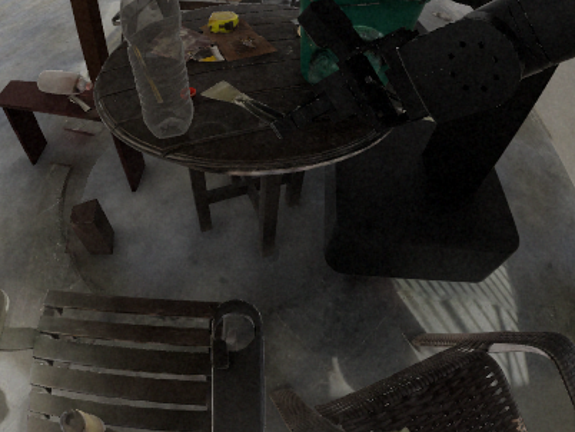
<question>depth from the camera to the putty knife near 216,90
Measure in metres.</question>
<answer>0.616 metres</answer>
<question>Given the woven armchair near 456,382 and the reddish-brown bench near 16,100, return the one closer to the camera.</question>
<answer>the woven armchair</answer>
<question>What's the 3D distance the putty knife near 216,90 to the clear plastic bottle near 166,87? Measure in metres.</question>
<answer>0.130 metres</answer>
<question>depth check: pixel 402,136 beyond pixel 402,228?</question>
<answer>yes</answer>
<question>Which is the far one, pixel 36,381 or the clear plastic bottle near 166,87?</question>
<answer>pixel 36,381</answer>
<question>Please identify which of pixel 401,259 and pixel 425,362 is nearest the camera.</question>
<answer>pixel 425,362</answer>
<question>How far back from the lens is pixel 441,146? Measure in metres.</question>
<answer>0.984 metres</answer>
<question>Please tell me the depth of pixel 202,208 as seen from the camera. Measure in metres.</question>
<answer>1.152 metres</answer>
